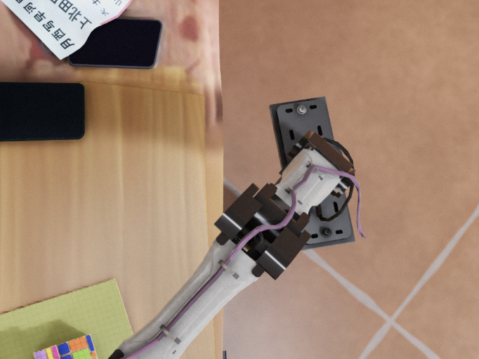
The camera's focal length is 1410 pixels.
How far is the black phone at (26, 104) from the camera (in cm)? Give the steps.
Real size ≈ 8.5 cm
Edges: (26, 82), (26, 141)
Apparent size = 141 − 82 = 59 px
Depth = focal length × real size ÷ apparent size = 1410 × 8.5 ÷ 59 = 203.1 cm
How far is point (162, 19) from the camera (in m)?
2.037
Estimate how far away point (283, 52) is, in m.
2.521
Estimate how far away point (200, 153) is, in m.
1.975
